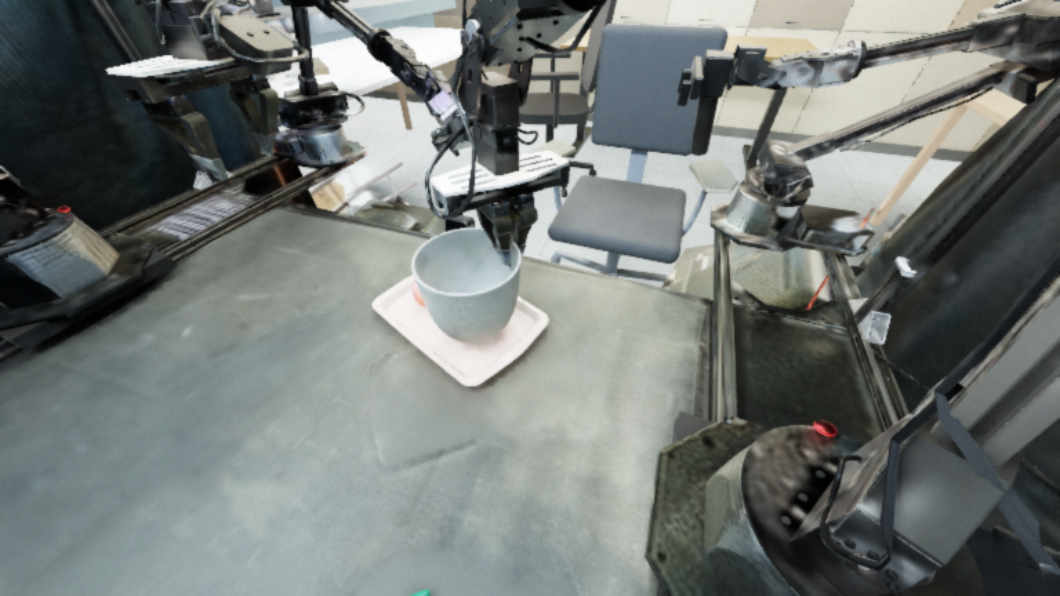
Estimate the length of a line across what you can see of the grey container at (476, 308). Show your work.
Actual span: about 14.3 cm
Opposite edges: (453, 230), (495, 336)
Apparent span = sqrt((495 - 453)^2 + (336 - 230)^2) = 114 px
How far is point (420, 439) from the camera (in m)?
0.378
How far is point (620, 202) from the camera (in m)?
1.395
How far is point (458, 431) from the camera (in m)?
0.384
